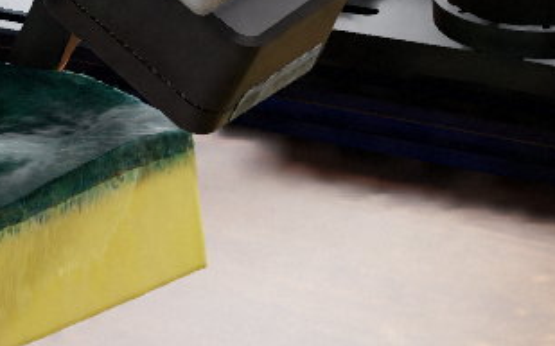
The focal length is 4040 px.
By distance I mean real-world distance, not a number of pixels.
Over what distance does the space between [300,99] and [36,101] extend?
369 mm

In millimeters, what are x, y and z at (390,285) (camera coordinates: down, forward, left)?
(30, 1086, -30)

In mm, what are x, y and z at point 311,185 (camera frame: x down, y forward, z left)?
(4, 1150, -10)

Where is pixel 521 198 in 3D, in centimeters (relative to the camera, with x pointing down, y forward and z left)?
(0.7, 113.2, -6.8)

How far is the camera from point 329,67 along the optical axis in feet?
3.881

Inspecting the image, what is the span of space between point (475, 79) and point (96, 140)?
35.4cm

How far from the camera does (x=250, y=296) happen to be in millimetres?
1087

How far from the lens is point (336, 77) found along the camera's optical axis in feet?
3.884

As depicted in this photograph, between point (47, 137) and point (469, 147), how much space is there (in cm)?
36.7

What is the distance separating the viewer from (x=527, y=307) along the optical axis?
1069 millimetres

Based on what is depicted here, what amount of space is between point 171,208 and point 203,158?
38.2 cm

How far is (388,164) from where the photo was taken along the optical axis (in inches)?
45.65

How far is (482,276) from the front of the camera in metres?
1.088

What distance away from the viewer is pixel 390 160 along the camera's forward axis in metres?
1.162

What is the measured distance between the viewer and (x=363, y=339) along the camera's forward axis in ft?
3.472

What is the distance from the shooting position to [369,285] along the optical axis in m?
1.087

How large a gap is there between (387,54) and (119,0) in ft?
1.393
